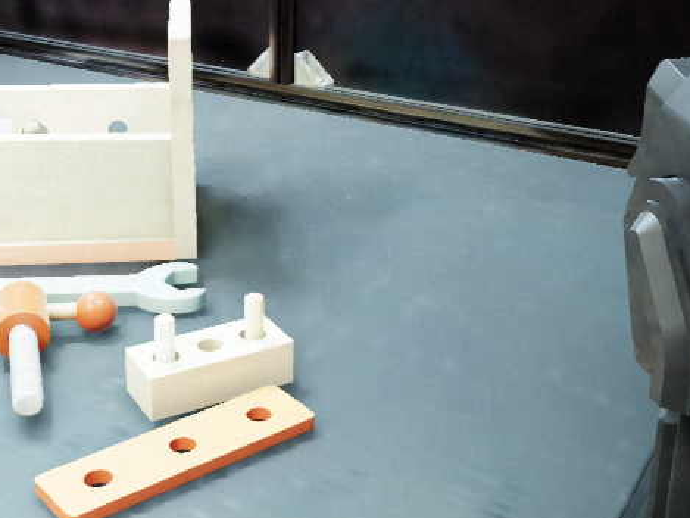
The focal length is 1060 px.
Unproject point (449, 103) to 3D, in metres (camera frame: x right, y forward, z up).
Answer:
(0.083, 0.839, 0.124)

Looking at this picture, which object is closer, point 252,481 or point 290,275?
point 252,481

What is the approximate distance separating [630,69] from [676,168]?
457 mm

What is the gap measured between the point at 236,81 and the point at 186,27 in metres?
0.341

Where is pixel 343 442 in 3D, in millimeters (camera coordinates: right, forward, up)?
(-1, 437, -73)

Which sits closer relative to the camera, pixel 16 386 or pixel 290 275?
pixel 16 386

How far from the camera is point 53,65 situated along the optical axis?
1002 millimetres

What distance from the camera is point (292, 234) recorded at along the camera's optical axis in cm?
63.1

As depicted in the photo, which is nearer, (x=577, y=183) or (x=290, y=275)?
(x=290, y=275)

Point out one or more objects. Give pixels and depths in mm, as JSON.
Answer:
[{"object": "wooden block", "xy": [230, 364], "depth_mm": 454}, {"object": "toy vise screw", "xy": [24, 346], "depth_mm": 460}]

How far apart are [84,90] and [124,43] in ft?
1.163

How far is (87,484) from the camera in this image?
40.1cm

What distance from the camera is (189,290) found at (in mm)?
536

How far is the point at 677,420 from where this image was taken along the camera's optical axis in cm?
34.1

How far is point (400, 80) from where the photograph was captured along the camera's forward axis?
0.850 metres

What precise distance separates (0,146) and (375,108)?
1.186 ft

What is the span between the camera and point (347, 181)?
718mm

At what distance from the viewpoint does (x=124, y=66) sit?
38.28 inches
